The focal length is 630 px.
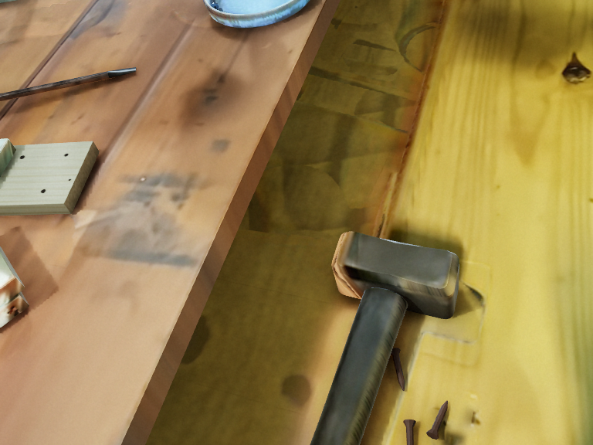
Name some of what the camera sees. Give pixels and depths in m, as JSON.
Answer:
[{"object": "long pale plank", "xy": [62, 172], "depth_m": 0.427}, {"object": "dark grey mallet", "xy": [405, 287], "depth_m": 0.454}]

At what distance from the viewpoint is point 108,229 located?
40.1cm

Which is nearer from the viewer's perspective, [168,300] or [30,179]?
[168,300]

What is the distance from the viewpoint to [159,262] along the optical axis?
375 mm

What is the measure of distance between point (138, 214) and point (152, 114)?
0.323 feet

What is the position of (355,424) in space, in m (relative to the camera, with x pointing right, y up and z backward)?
(0.038, -0.130, -0.407)

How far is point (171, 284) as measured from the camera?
363 mm

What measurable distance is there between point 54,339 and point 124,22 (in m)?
0.321

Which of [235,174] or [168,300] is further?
[235,174]

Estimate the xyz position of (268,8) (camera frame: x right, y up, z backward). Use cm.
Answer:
(-2.3, 17.8, -52.5)

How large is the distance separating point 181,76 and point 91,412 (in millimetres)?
271

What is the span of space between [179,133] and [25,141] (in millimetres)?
125

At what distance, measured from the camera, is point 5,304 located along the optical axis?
36.1 cm

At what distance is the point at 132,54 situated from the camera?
1.723 feet

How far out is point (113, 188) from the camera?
42.5cm

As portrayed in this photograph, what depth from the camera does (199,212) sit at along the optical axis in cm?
39.5

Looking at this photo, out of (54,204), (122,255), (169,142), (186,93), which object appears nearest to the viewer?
(122,255)

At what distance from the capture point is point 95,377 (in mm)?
333
